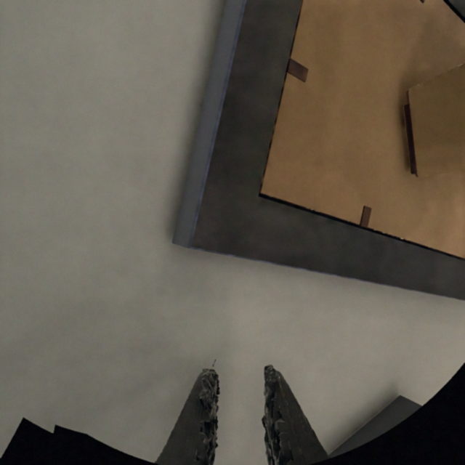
- Could you estimate how far the surface at (154, 301) is from the camera (cm)? Tell me briefly.
- 11 cm from the camera.
- how far the surface at (362, 403) from gripper fingers
(in cm) Tell me briefly.
- Around 9 cm, I'd say.
- From the wrist camera, does the surface at (3, 112) show up left or right of the gripper? Tell me briefly.
- Left for the surface at (3, 112).
